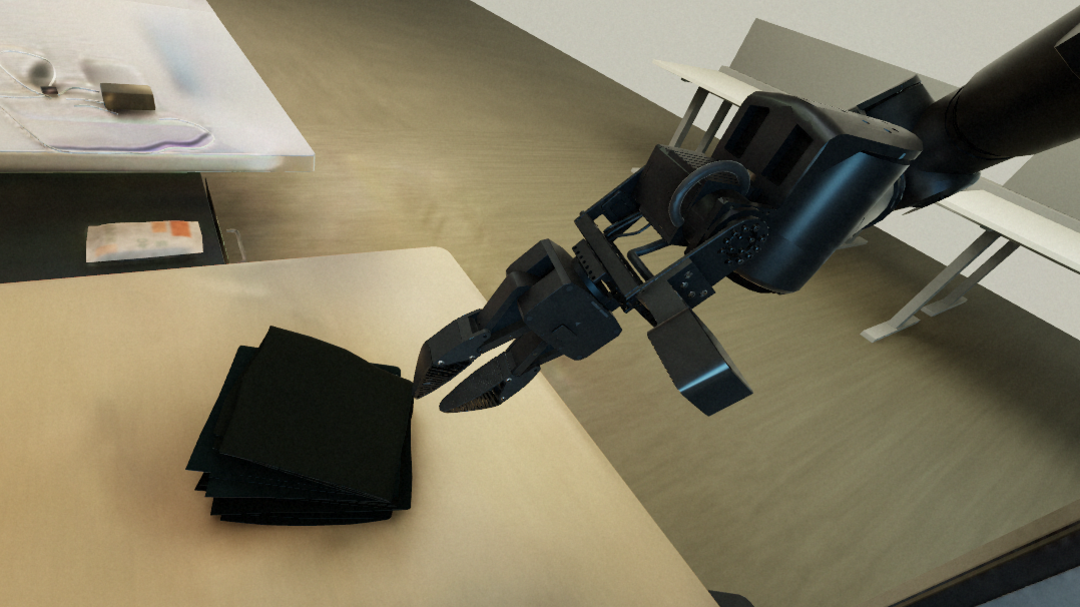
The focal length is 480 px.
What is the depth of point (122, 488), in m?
0.420
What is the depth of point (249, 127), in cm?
98.1
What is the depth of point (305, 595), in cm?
39.2
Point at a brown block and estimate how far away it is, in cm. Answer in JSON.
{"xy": [145, 102], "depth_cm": 91.8}
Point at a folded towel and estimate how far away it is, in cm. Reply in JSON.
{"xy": [310, 397], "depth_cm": 46.6}
